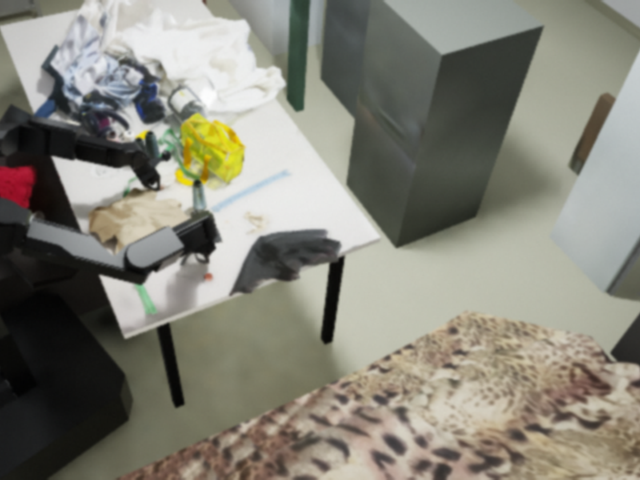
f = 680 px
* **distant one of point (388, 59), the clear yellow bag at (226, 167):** point (388, 59)
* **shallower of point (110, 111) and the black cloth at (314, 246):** black cloth at (314, 246)
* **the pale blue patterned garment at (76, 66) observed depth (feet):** 9
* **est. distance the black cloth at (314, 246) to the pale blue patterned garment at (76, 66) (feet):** 4
